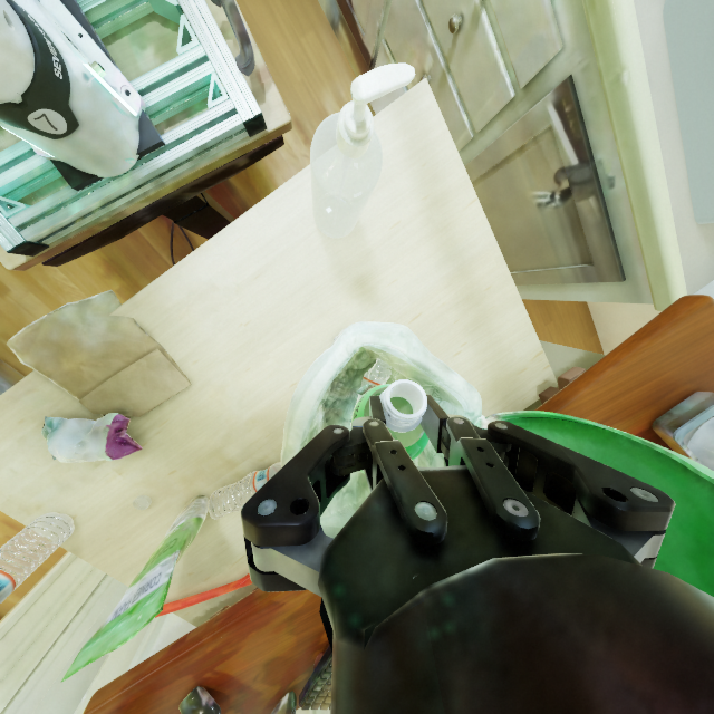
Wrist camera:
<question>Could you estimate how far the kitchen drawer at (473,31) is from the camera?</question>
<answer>About 59.1 centimeters.</answer>
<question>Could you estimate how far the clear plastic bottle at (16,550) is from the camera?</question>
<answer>About 39.3 centimeters.</answer>
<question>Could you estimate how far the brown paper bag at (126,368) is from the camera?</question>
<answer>About 41.4 centimeters.</answer>
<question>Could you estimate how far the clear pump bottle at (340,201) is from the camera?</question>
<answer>About 24.1 centimeters.</answer>
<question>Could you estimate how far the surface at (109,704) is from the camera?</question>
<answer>About 42.5 centimeters.</answer>
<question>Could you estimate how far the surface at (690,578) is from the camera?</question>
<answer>About 10.5 centimeters.</answer>
